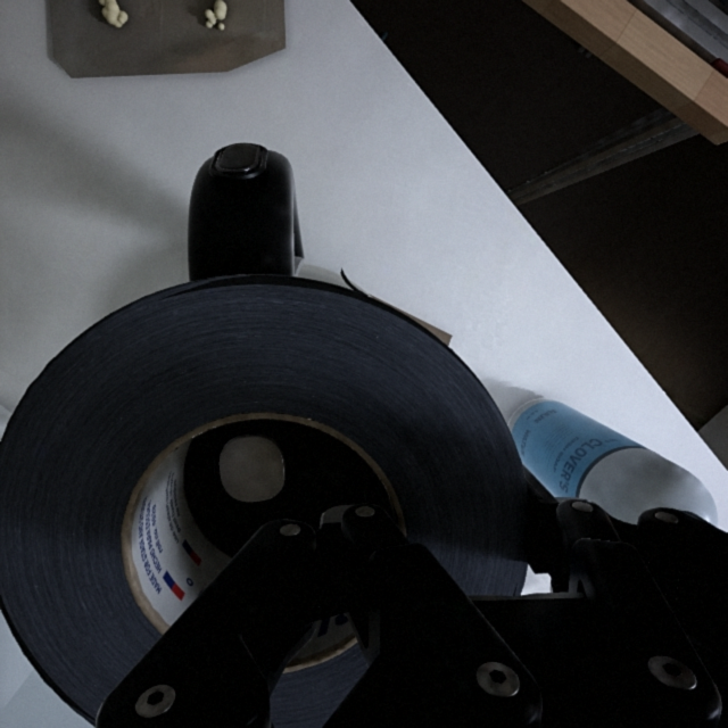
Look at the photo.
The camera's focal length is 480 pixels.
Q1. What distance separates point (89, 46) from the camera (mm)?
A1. 350 millimeters

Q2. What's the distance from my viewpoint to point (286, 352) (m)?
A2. 0.126 meters

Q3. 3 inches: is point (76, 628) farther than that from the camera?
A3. yep

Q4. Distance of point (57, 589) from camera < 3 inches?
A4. nope

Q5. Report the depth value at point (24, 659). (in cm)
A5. 24.6 centimeters

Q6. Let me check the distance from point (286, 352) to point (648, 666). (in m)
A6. 0.096 meters

